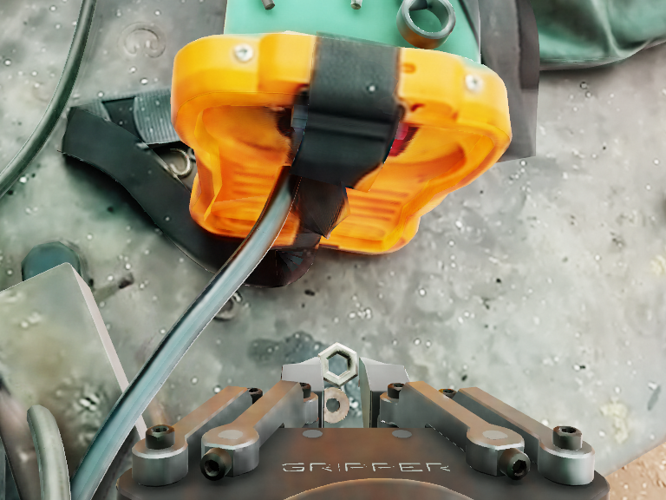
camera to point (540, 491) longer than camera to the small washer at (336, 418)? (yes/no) no
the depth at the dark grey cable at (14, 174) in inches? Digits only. 15.0
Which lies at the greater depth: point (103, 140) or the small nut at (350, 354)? point (103, 140)
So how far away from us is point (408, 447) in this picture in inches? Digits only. 5.1
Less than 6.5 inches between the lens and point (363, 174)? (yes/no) no
